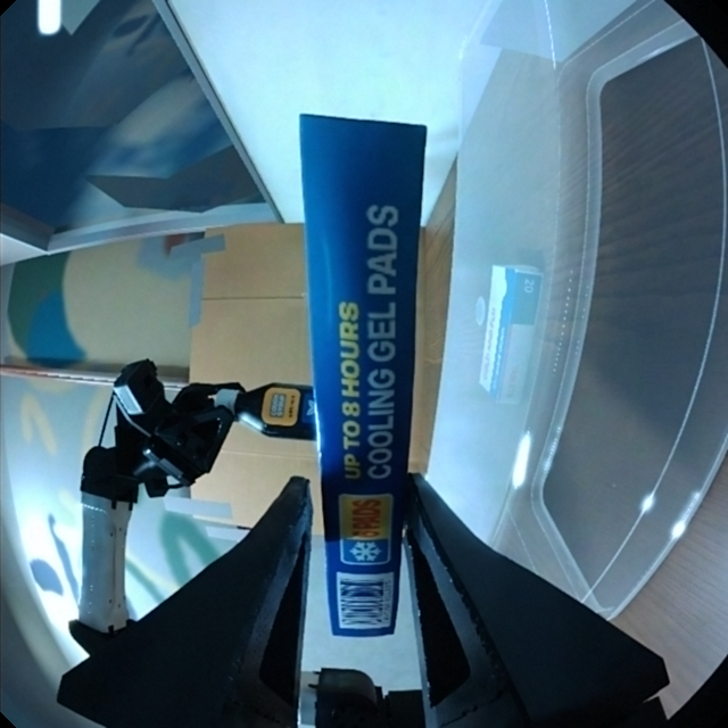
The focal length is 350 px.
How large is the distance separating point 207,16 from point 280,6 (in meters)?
0.08

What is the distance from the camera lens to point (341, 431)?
0.07m

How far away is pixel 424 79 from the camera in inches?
13.21

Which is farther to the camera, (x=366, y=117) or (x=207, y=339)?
(x=207, y=339)

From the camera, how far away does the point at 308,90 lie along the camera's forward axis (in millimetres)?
365

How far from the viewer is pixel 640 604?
10.6 centimetres

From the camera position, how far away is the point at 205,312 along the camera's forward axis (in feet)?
2.71

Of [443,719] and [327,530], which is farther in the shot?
[327,530]

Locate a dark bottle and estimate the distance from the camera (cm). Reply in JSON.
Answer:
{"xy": [282, 414], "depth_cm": 28.9}

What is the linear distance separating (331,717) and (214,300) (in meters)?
0.88

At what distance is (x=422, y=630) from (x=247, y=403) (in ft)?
0.86

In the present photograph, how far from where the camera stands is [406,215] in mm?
58

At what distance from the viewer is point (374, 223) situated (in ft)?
0.19

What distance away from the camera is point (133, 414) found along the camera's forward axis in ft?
0.95

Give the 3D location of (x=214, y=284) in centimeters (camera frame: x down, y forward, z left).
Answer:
(-20.5, 82.8, 38.8)

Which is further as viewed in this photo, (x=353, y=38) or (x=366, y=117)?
(x=366, y=117)

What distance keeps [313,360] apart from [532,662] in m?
0.06

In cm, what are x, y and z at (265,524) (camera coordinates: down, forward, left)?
(3.2, 6.3, 2.0)

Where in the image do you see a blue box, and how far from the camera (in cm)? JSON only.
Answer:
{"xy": [353, 337], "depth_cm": 6.5}
